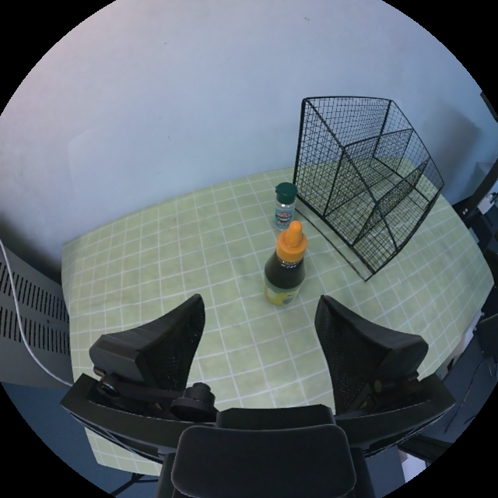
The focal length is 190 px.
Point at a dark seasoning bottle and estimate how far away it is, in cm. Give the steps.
Pixel: (286, 288)
Edge pixels: (263, 272), (301, 284)
Size in pixels = √((301 - 263)² + (284 - 272)²) = 40 px
Actual size ≈ 5.0 cm
Distance from the camera = focal length × actual size / size in pixels = 190 × 5.0 / 40 = 23.8 cm
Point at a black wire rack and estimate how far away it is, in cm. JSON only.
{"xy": [299, 198], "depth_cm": 37.0}
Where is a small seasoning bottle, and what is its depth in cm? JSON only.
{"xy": [281, 221], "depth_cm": 35.5}
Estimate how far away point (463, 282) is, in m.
0.278
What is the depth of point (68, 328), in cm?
39.0
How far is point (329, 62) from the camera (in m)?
0.254
